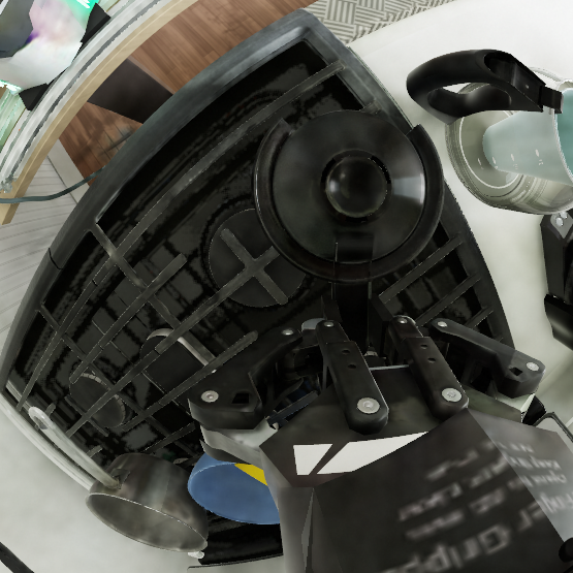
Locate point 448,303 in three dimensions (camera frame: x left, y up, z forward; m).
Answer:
(-0.172, -0.018, 0.271)

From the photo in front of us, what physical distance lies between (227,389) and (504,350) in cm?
10.7

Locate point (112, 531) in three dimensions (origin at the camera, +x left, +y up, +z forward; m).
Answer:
(0.391, -0.534, 0.383)

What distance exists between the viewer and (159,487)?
0.930 feet

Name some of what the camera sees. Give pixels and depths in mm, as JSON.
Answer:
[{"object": "black lid", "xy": [346, 168], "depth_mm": 134}, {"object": "steel saucepan", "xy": [126, 495], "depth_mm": 252}, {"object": "glass coffee kettle", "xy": [484, 136], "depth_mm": 175}]

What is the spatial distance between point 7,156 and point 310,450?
0.539 metres

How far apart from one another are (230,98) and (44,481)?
74.2cm

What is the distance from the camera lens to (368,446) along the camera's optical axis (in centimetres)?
6.3

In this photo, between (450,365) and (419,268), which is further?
(419,268)

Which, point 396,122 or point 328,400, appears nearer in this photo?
point 328,400

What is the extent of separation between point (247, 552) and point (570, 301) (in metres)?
0.694

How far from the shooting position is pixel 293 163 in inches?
5.29

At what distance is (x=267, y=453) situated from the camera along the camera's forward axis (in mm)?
65

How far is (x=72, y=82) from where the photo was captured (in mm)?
250

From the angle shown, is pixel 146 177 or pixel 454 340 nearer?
pixel 454 340

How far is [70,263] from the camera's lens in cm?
28.9

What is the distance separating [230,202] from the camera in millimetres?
296

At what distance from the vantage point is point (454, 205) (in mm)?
239
